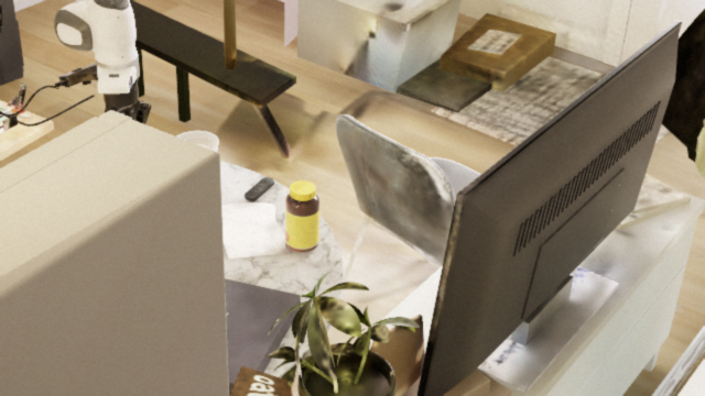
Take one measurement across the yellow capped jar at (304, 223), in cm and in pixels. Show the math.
True size ≈ 7.8 cm
Endpoints: (285, 223), (319, 223)
Size in pixels = 319 - 285 = 34 px
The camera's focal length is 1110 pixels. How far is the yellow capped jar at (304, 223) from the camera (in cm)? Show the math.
Distance = focal length · true size / size in pixels = 1110 · 7.8 / 34 = 254.6 cm
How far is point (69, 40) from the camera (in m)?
2.283
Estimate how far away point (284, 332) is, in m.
2.352
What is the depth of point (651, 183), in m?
3.103
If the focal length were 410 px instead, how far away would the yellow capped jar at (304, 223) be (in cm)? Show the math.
Distance = focal length · true size / size in pixels = 410 · 7.8 / 34 = 94.1 cm
